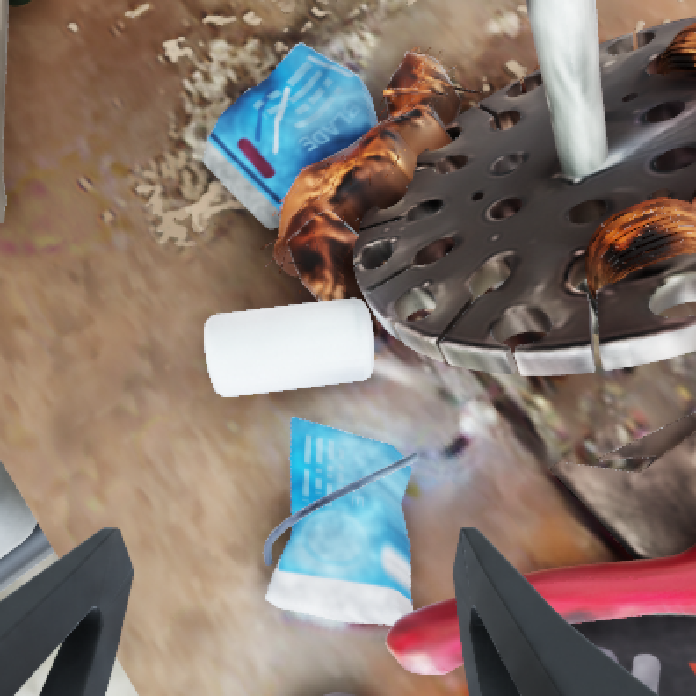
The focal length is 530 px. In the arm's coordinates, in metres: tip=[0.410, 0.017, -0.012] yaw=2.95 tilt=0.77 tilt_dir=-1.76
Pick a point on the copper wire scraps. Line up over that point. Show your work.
Copper wire scraps: at (345, 192)
Spot straight below the gripper: (311, 534)
Gap right in the image ≈ 0.012 m
Gap up in the image ≈ 0.113 m
Image right, in the arm's axes = (cos(yaw), sin(yaw)) = (cos(2.95), sin(2.95)) = (-0.982, 0.190)
Image up, in the arm's axes = (-sin(yaw), cos(yaw)) = (-0.190, -0.982)
Move = gap right * image right + gap up * image up = 0.012 * (-0.982, 0.190) + 0.113 * (-0.190, -0.982) = (-0.033, -0.109) m
Goal = tip + move = (0.410, 0.017) + (-0.033, -0.109) = (0.377, -0.092) m
Distance to move = sqrt((-0.033)^2 + (-0.109)^2) = 0.114 m
Lined up to begin with (within 0.02 m)? 0.114 >= 0.02, so no
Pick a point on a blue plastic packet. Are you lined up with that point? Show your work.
Blue plastic packet: at (319, 561)
Spot straight below the gripper: (311, 534)
Gap right in the image ≈ 0.003 m
Gap up in the image ≈ -0.009 m
Image right, in the arm's axes = (cos(yaw), sin(yaw)) = (cos(2.95), sin(2.95)) = (-0.982, 0.190)
Image up, in the arm's axes = (-sin(yaw), cos(yaw)) = (-0.190, -0.982)
Move = gap right * image right + gap up * image up = 0.003 * (-0.982, 0.190) + (-0.009) * (-0.190, -0.982) = (-0.001, 0.009) m
Goal = tip + move = (0.410, 0.017) + (-0.001, 0.009) = (0.409, 0.026) m
Distance to move = sqrt((-0.001)^2 + 0.009^2) = 0.009 m
Lined up (within 0.02 m)? 0.009 < 0.02, so yes
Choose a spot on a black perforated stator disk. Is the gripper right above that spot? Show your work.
Black perforated stator disk: at (609, 210)
Spot straight below the gripper: (311, 534)
Gap right in the image ≈ 0.076 m
Gap up in the image ≈ 0.080 m
Image right, in the arm's axes = (cos(yaw), sin(yaw)) = (cos(2.95), sin(2.95)) = (-0.982, 0.190)
Image up, in the arm's axes = (-sin(yaw), cos(yaw)) = (-0.190, -0.982)
Move = gap right * image right + gap up * image up = 0.076 * (-0.982, 0.190) + 0.080 * (-0.190, -0.982) = (-0.090, -0.064) m
Goal = tip + move = (0.410, 0.017) + (-0.090, -0.064) = (0.320, -0.047) m
Distance to move = sqrt((-0.090)^2 + (-0.064)^2) = 0.110 m
Lined up (within 0.02 m)? 0.110 >= 0.02, so no
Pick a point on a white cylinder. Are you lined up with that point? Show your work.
White cylinder: at (255, 361)
Spot straight below the gripper: (311, 534)
Gap right in the image ≈ -0.016 m
Gap up in the image ≈ 0.053 m
Image right, in the arm's axes = (cos(yaw), sin(yaw)) = (cos(2.95), sin(2.95)) = (-0.982, 0.190)
Image up, in the arm's axes = (-sin(yaw), cos(yaw)) = (-0.190, -0.982)
Move = gap right * image right + gap up * image up = -0.016 * (-0.982, 0.190) + 0.053 * (-0.190, -0.982) = (0.006, -0.055) m
Goal = tip + move = (0.410, 0.017) + (0.006, -0.055) = (0.416, -0.038) m
Distance to move = sqrt(0.006^2 + (-0.055)^2) = 0.055 m
Lined up (within 0.02 m)? 0.055 >= 0.02, so no
